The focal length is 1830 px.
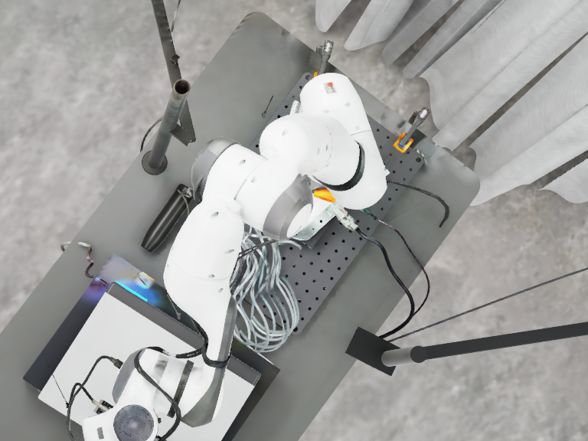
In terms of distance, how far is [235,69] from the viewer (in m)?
3.738

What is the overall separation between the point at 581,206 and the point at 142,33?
121.0cm

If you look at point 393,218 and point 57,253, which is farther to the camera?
point 57,253

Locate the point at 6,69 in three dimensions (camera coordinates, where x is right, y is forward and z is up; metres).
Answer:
(-0.719, 4.586, 0.378)

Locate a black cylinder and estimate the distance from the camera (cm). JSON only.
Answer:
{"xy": [153, 235], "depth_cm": 363.8}

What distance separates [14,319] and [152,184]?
386 mm

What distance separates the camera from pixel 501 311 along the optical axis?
467.0 centimetres

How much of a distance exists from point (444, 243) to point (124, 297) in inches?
53.31

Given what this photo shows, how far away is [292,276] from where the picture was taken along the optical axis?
145.04 inches

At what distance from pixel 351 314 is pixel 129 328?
0.473 meters

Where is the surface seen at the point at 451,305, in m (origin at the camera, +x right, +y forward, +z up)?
(0.400, 4.656, -0.215)

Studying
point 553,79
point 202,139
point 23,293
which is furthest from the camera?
point 23,293

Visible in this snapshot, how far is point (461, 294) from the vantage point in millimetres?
4662

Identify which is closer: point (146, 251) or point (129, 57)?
point (146, 251)

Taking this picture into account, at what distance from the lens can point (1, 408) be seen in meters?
3.599

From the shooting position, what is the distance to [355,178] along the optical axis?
327.6 cm

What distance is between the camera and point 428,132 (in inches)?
184.82

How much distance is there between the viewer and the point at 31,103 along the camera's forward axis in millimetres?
4585
